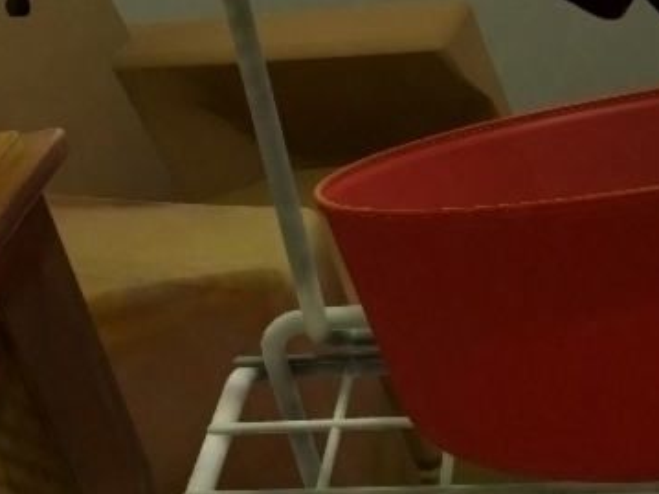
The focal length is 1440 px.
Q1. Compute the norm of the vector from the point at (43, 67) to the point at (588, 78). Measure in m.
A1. 0.8 m

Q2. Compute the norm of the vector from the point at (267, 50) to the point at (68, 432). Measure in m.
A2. 1.0 m

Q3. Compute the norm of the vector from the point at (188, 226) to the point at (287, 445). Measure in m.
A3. 0.2 m

